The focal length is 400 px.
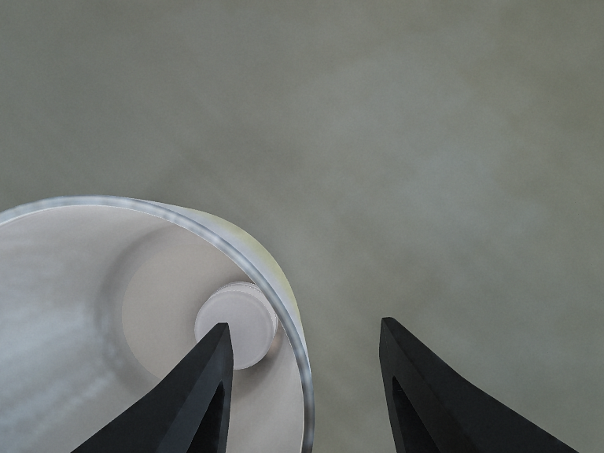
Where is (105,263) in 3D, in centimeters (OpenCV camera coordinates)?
(-7.8, 1.5, 15.3)

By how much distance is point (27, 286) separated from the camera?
0.117m

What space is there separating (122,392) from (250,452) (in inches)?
2.56

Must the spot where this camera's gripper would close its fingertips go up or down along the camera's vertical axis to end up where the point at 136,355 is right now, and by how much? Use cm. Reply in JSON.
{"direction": "down", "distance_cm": 2.3}

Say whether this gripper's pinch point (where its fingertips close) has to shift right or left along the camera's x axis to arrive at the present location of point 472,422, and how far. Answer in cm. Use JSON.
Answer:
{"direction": "right", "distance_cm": 2.5}

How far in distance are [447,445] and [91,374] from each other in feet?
0.444

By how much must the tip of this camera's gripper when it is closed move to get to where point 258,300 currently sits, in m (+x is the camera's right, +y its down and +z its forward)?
(-0.017, -0.003, 0.037)

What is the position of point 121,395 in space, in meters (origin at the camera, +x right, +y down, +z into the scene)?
(-0.072, 0.067, 0.154)

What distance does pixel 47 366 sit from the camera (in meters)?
0.132

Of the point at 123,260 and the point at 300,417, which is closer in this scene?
the point at 300,417

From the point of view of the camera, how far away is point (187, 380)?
7.5cm

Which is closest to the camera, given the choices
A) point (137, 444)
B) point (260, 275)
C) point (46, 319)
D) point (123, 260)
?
point (137, 444)

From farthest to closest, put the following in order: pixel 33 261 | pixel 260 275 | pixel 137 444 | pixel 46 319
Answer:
pixel 46 319
pixel 33 261
pixel 260 275
pixel 137 444

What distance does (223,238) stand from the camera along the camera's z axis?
0.269 ft

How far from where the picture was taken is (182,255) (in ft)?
0.531

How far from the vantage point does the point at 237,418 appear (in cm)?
14.7

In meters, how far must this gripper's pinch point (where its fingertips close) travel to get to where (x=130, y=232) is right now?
0.081

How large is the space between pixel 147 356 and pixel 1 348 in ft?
0.190

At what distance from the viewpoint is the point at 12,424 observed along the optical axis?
0.368 ft

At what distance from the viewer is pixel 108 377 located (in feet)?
0.508

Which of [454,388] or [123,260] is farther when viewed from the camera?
[123,260]

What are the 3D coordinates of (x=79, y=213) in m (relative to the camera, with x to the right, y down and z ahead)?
(-0.056, -0.003, 0.097)

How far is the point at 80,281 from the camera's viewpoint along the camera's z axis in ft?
0.474

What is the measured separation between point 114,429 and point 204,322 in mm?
85

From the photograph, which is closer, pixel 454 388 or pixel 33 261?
pixel 454 388

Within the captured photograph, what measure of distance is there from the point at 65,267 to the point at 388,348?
108 millimetres
